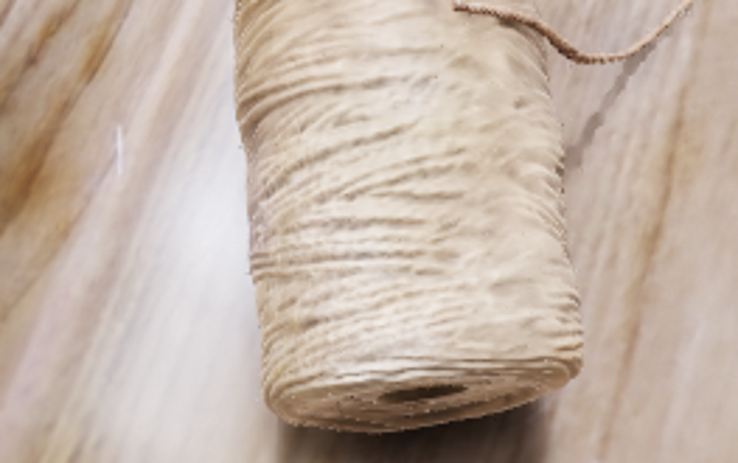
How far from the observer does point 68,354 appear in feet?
0.743

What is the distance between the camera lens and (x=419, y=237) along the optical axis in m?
0.172

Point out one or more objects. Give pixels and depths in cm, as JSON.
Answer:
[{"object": "twine roll", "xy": [436, 287], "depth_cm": 16.9}]

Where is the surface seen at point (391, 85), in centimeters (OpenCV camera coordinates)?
(0.4, -2.7, 18.2)

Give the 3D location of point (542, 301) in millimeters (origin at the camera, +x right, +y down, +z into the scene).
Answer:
(31, 13, 175)

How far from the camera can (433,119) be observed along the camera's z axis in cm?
17.9

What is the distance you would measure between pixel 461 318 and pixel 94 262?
0.363ft

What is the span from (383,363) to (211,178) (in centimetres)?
9.7

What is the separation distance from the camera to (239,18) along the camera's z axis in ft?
0.685

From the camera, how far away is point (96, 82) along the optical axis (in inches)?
9.92

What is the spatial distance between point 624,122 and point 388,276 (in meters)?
0.112

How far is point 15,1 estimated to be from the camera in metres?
0.259

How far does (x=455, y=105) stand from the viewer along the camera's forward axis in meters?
0.181

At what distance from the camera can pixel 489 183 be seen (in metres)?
0.179
